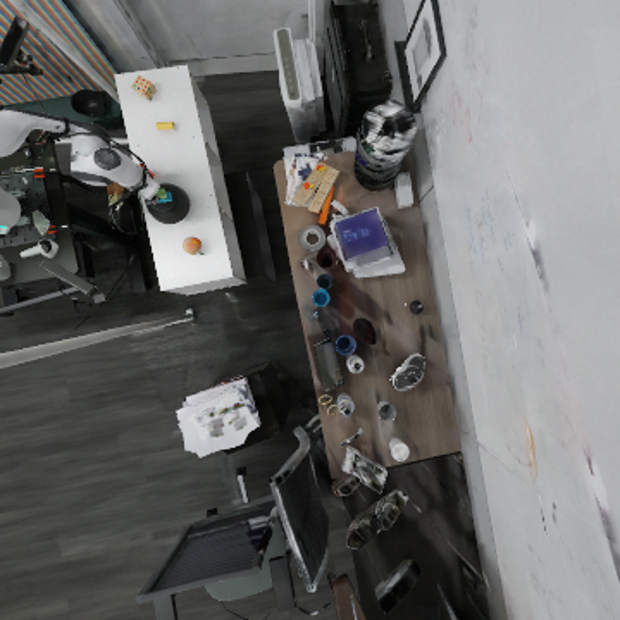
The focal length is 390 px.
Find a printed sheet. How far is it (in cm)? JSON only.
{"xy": [212, 417], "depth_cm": 176.5}
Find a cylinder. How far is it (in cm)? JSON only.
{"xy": [403, 131], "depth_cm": 139.0}
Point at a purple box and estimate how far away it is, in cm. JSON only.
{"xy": [353, 229], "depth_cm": 152.2}
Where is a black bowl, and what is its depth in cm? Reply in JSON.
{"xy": [171, 214], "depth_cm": 155.7}
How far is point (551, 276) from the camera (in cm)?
93.3
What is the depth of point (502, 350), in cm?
126.0
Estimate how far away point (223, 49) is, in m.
2.34
